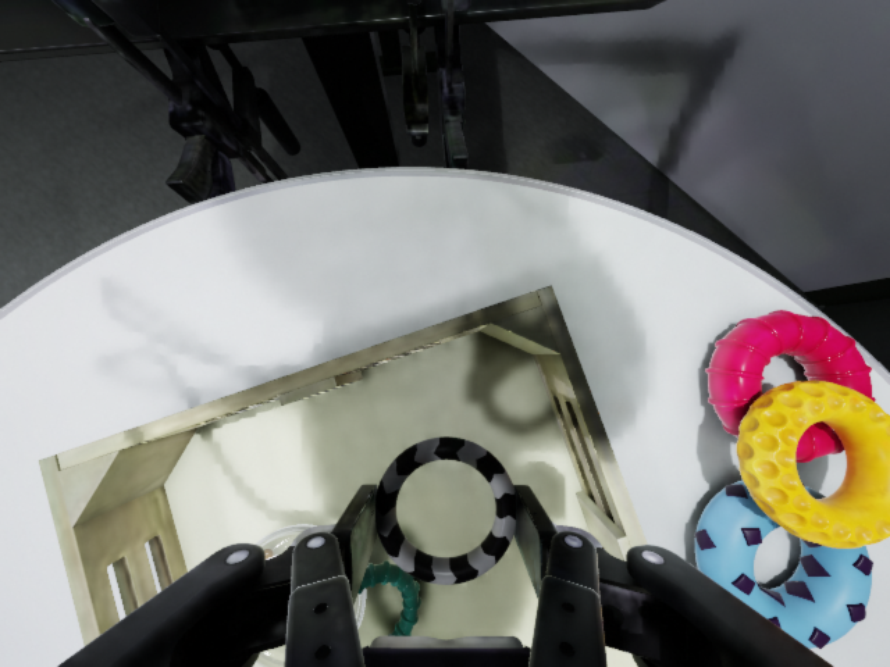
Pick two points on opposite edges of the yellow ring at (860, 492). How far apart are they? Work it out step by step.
True size: about 8.5 cm
Edge pixels: (812, 380), (812, 541)
Size in the image = 541 - 380 = 161 px
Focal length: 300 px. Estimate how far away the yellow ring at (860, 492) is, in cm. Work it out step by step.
Depth = focal length * true size / size in the image = 300 * 8.5 / 161 = 15.8 cm
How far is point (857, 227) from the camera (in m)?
1.014
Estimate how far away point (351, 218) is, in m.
0.216
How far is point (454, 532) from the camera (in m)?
0.197
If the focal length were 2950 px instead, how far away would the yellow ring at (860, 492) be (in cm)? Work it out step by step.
Depth = focal length * true size / size in the image = 2950 * 8.5 / 161 = 155.7 cm
